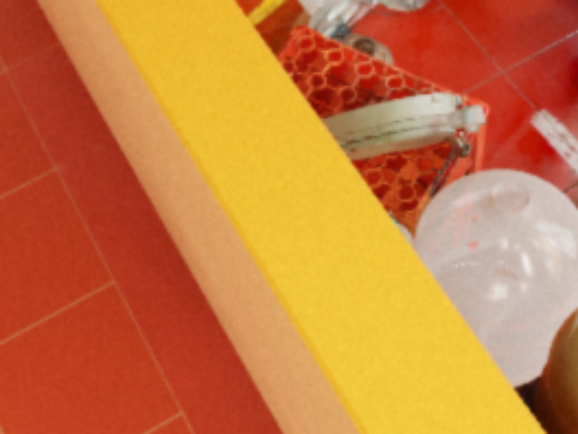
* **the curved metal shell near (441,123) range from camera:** 168 centimetres
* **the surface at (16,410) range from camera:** 190 centimetres
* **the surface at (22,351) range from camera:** 195 centimetres
